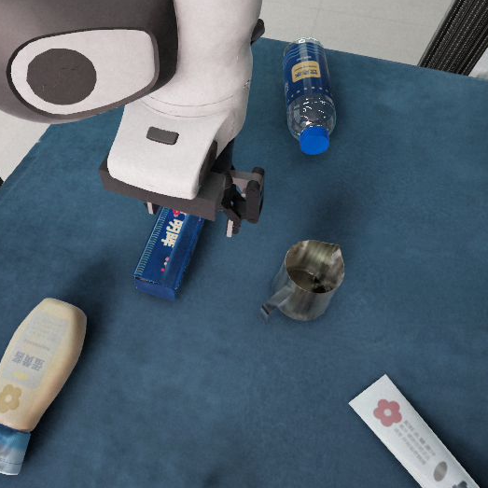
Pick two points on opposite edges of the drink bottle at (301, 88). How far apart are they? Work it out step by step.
True size ≈ 6.8 cm
Opposite edges: (284, 90), (331, 86)
Size in the image = √((331 - 284)² + (90 - 86)²) = 47 px
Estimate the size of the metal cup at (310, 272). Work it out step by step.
True size ≈ 9.5 cm
Opposite edges: (289, 317), (326, 242)
Size in the image = √((326 - 289)² + (317 - 242)²) = 84 px
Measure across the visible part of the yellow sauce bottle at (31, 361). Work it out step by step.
True size ≈ 6.7 cm
Opposite edges: (6, 349), (66, 379)
Size in the image = √((66 - 6)² + (379 - 349)²) = 67 px
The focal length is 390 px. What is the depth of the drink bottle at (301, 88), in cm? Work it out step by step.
Depth = focal length · true size / size in the image = 390 · 6.8 / 47 = 56.4 cm
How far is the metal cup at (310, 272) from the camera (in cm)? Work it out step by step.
Depth = focal length · true size / size in the image = 390 · 9.5 / 84 = 44.1 cm
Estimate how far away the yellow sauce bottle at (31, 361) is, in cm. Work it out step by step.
Depth = focal length · true size / size in the image = 390 · 6.7 / 67 = 39.0 cm
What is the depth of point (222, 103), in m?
0.26
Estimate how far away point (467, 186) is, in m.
0.54
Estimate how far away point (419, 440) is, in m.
0.36
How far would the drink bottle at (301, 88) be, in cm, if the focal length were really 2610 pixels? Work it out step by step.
Depth = focal length · true size / size in the image = 2610 · 6.8 / 47 = 377.6 cm
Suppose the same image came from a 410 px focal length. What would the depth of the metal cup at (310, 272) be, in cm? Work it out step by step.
Depth = focal length · true size / size in the image = 410 · 9.5 / 84 = 46.4 cm
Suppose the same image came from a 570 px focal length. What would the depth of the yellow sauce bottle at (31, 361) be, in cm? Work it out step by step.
Depth = focal length · true size / size in the image = 570 · 6.7 / 67 = 57.0 cm
